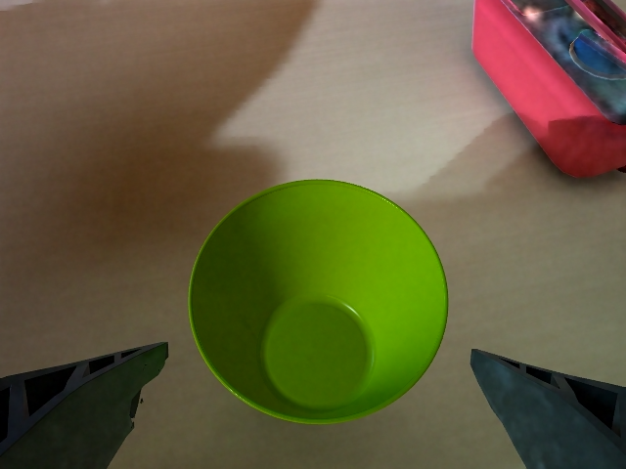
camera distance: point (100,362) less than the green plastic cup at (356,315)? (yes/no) Yes
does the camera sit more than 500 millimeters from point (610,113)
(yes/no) No
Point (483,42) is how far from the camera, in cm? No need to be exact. 27 centimeters from the camera.
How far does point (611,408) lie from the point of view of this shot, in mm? 80 millimeters or so.
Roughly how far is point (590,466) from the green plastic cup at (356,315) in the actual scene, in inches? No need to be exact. Best guess: 5 inches.
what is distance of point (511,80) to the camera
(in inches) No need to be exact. I'd say 10 inches.
